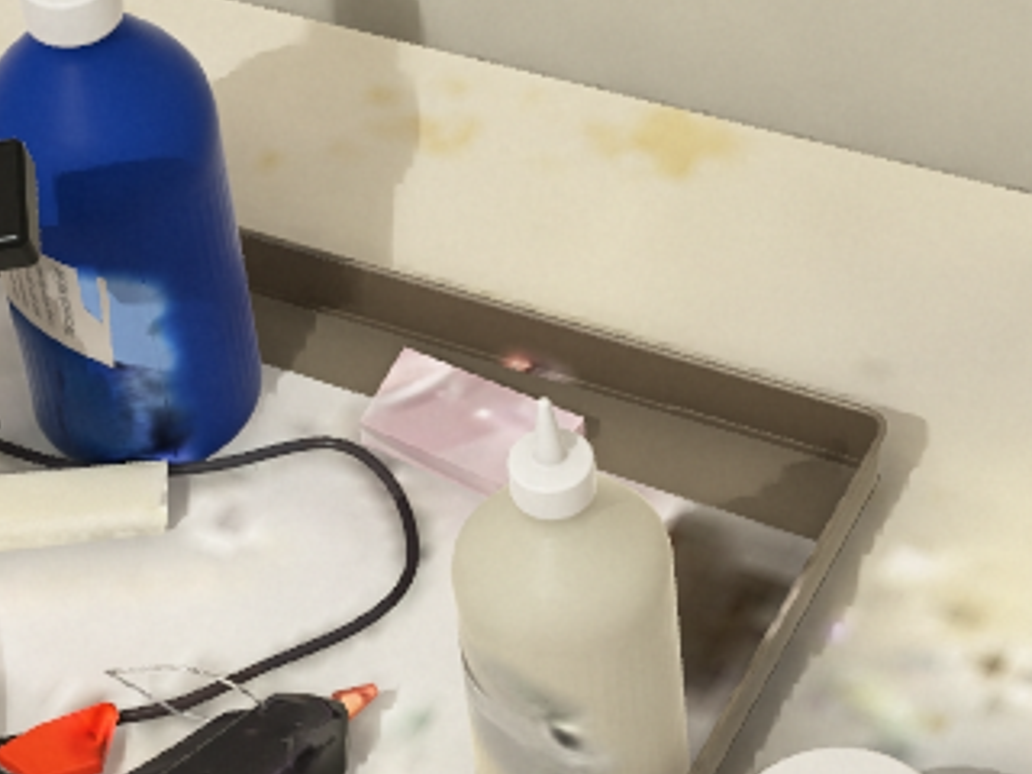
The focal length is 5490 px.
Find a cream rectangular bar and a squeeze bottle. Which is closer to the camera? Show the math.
Cream rectangular bar: at (95, 491), depth ~ 211.9 cm
Squeeze bottle: at (553, 672), depth ~ 192.2 cm
Comparison: 192.2 < 211.9
Closer: squeeze bottle
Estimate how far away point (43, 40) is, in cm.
201.0
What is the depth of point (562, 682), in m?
1.925
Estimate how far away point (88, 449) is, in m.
2.141
